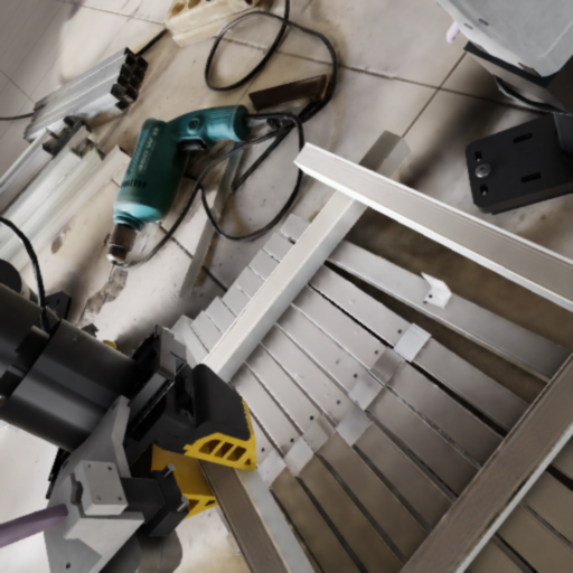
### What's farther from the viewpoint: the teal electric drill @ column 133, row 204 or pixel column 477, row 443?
The teal electric drill @ column 133, row 204.

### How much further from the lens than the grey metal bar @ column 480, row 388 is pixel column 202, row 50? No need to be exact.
49 cm.

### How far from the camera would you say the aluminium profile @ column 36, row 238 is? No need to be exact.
86 cm.

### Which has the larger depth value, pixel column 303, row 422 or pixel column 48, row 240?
Pixel column 48, row 240.

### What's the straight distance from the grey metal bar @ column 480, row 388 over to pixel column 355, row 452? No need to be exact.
10 cm.

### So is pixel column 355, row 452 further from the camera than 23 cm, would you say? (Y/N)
Y.

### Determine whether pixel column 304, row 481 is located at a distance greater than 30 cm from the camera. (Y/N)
Y.

